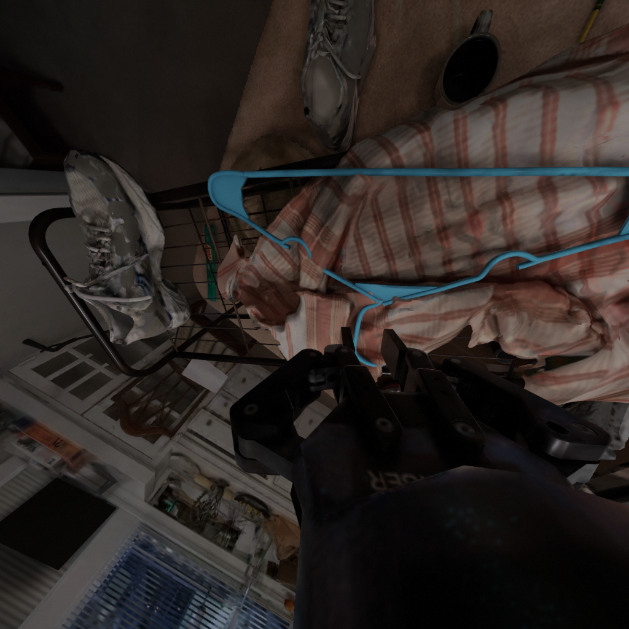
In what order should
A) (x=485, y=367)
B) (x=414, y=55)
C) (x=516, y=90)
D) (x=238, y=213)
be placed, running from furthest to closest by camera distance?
(x=485, y=367) → (x=414, y=55) → (x=238, y=213) → (x=516, y=90)

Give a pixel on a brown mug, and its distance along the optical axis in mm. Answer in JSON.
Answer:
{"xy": [464, 72], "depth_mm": 370}

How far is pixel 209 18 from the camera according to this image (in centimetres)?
101.3

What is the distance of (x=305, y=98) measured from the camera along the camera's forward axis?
0.37m

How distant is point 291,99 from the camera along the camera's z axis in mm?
459

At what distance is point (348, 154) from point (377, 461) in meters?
0.25

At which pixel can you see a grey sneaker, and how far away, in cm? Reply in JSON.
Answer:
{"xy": [123, 209], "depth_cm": 27.6}

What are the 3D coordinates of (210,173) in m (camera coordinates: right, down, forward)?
(-0.648, -0.882, 1.354)

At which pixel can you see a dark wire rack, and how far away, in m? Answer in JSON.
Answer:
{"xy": [40, 219], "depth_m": 0.286}

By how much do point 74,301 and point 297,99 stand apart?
21.86 inches

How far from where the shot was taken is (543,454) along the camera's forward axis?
76 mm

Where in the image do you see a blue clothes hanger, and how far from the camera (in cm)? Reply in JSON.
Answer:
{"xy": [226, 190], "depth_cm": 24.6}

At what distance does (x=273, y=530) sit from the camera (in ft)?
4.61

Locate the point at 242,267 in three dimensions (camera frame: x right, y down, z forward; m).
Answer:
(-0.100, -0.065, 0.300)

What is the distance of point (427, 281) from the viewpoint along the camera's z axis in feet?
0.81

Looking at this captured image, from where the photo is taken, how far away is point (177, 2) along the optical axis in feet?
3.34

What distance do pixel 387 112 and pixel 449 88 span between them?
0.343 feet

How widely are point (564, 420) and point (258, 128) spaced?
67.1cm

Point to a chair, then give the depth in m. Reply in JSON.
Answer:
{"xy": [129, 429], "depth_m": 1.273}

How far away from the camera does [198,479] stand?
1.44 meters

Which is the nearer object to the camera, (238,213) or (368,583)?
(368,583)

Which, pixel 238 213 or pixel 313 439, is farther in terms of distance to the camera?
pixel 238 213
